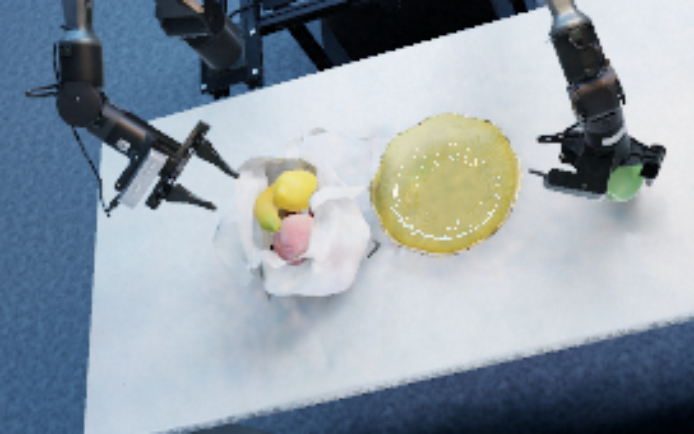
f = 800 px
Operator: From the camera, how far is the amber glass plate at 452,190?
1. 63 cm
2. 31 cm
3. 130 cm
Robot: 3
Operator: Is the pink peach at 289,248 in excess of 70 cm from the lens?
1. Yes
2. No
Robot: 1
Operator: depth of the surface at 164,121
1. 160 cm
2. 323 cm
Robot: 1
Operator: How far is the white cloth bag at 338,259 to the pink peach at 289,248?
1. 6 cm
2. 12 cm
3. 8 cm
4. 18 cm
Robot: 3
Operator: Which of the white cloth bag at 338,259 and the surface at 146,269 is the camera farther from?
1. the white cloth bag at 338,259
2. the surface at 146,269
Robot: 2
